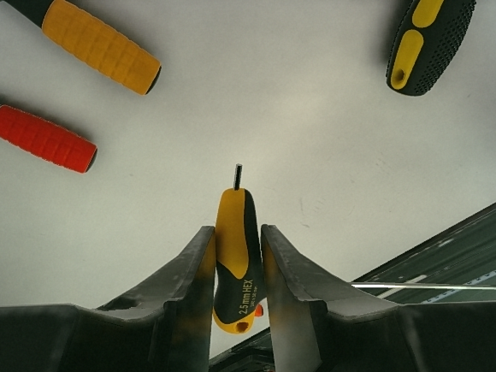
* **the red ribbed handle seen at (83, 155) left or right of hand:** left
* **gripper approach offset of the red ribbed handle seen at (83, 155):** 7.7 cm
